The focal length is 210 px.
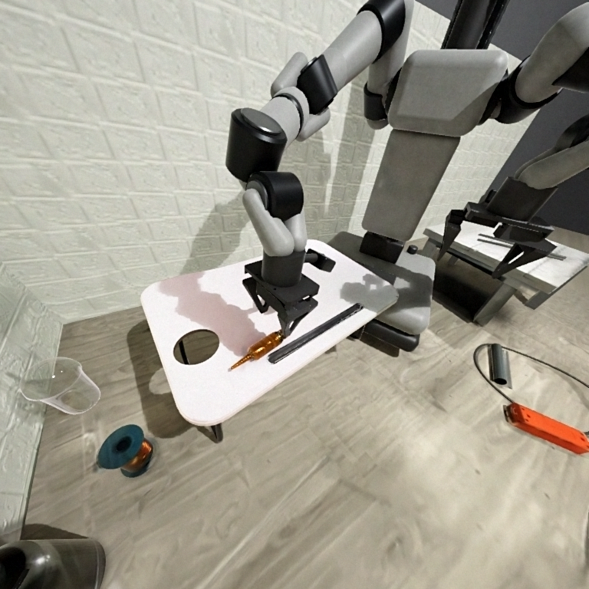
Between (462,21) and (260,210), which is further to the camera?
(462,21)

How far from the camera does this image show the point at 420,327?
62.6 cm

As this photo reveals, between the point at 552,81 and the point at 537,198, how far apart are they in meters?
0.278

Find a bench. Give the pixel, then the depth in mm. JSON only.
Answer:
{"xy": [525, 281], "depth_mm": 703}

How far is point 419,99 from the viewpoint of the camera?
0.466m

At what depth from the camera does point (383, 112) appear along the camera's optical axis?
1.827ft

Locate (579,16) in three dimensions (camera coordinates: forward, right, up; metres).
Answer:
(0.302, 0.419, 0.409)

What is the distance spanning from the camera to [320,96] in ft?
1.235

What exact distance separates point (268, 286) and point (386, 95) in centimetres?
59.3

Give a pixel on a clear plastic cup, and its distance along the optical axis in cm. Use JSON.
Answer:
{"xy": [67, 391], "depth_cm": 45.5}

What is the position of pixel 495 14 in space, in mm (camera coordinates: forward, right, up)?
(442, 433, 603)

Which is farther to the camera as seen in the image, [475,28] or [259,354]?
[475,28]

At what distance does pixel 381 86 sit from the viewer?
1.688 feet

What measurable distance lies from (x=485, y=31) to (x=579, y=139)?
47.4 cm

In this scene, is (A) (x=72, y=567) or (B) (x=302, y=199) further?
(A) (x=72, y=567)

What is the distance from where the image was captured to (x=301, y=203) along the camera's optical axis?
0.249 m

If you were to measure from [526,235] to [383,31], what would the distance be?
477 millimetres

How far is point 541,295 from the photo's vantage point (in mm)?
993

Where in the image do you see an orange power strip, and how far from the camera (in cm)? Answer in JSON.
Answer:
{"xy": [548, 429], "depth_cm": 57.0}

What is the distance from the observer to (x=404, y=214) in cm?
62.5
